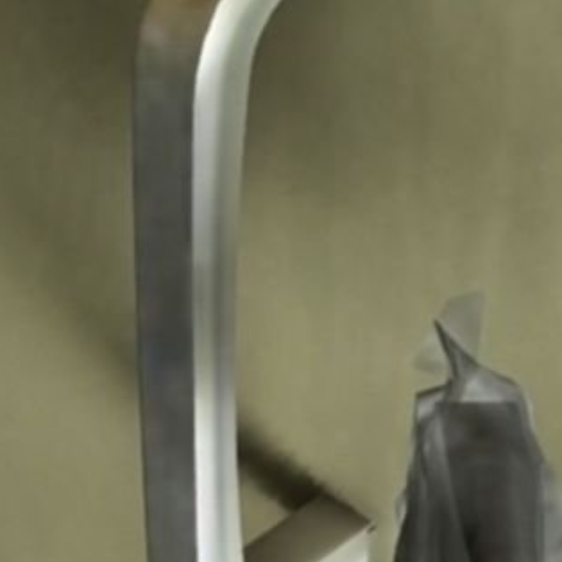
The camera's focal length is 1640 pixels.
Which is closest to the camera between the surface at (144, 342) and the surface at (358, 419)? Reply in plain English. Pretty sure it's the surface at (144, 342).
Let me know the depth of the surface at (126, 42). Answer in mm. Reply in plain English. I'd estimate 201 millimeters.
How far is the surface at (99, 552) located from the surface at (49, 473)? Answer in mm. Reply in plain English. Looks like 15 millimeters.
